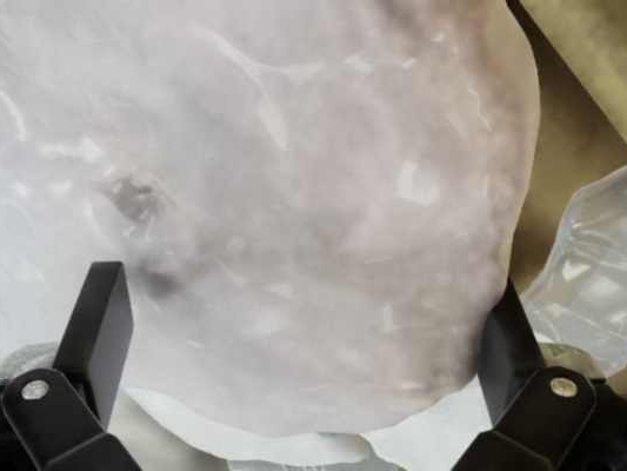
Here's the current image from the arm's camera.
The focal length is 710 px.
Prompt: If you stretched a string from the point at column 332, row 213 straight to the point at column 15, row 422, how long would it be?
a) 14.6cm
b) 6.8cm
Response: b) 6.8cm

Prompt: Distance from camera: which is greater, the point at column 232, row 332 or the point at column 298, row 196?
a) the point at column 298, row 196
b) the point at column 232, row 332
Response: b) the point at column 232, row 332

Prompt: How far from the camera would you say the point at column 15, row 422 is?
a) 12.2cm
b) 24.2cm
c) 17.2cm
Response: a) 12.2cm

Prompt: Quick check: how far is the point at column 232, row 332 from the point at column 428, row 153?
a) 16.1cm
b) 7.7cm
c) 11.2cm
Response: b) 7.7cm

